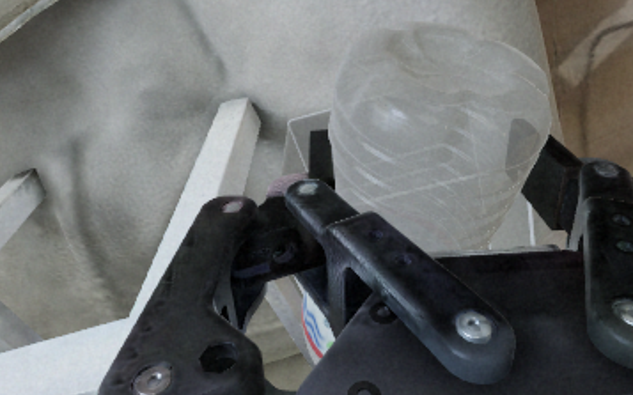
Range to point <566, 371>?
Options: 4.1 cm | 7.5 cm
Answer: 7.5 cm
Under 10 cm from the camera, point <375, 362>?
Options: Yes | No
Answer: Yes
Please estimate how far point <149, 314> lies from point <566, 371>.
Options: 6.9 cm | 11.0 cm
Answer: 6.9 cm
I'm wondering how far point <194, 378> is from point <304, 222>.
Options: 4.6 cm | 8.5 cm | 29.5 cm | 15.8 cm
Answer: 4.6 cm
